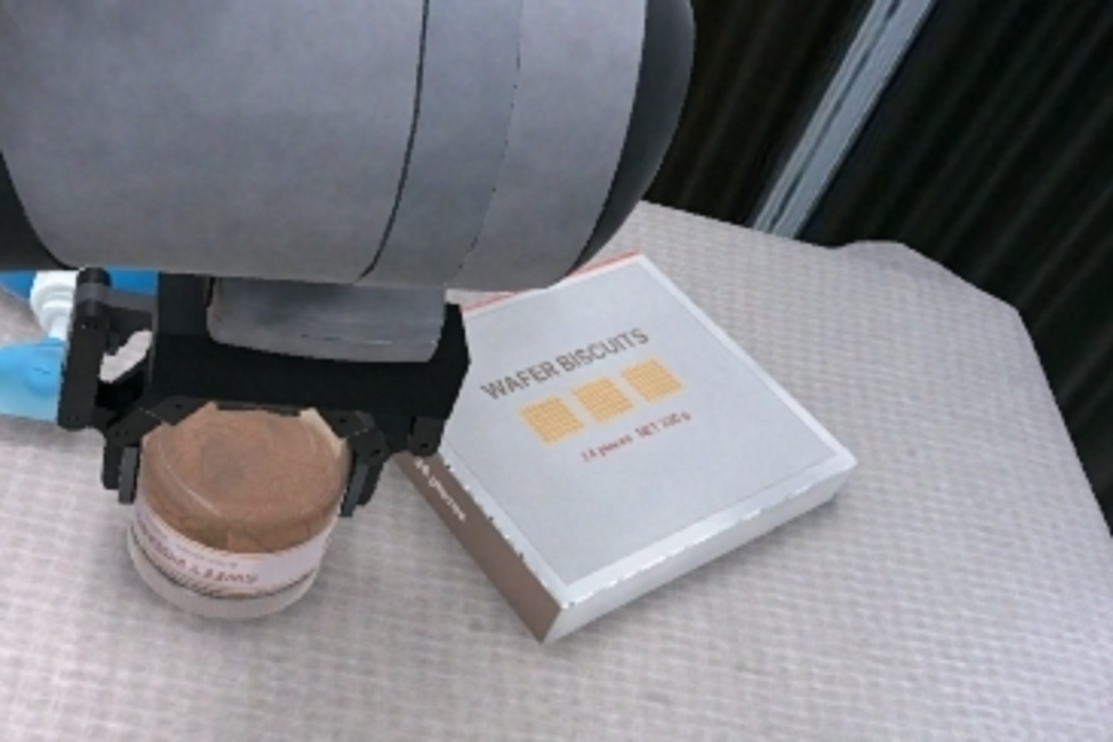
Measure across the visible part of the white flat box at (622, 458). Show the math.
True span ≈ 17.0 cm
Endpoints: (496, 298), (705, 562)
Span in pixels = sqrt((705 - 496)^2 + (562 - 298)^2) = 337 px
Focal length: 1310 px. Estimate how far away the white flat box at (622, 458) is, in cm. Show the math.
Distance = focal length * true span / span in pixels = 1310 * 17.0 / 337 = 66.1 cm
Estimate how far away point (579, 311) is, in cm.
67.5
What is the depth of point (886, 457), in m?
0.71
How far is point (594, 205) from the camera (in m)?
0.27
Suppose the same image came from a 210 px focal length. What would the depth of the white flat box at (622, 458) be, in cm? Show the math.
Distance = focal length * true span / span in pixels = 210 * 17.0 / 337 = 10.6 cm
